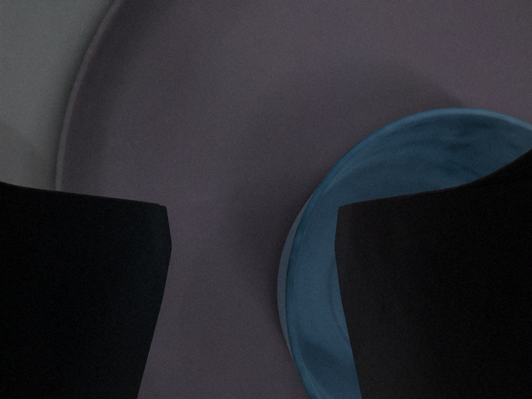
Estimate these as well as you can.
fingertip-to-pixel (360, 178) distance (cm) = 10.8
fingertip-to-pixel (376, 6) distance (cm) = 14.8
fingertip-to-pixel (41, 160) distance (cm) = 12.0
